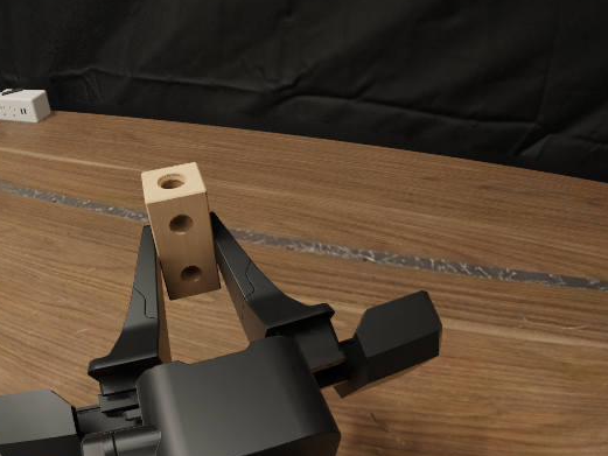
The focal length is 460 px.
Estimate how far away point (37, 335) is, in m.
0.39
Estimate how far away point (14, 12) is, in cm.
80.6
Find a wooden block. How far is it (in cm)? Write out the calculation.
Pixel: (195, 260)
Endpoints: (153, 237), (211, 224)
Size in pixels = sqrt((211 - 153)**2 + (237 - 224)**2) = 59 px
True size ~ 2.6 cm
Depth = focal length * true size / size in pixels = 460 * 2.6 / 59 = 20.3 cm
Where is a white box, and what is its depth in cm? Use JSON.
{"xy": [11, 103], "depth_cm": 80.2}
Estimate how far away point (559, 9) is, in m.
0.52
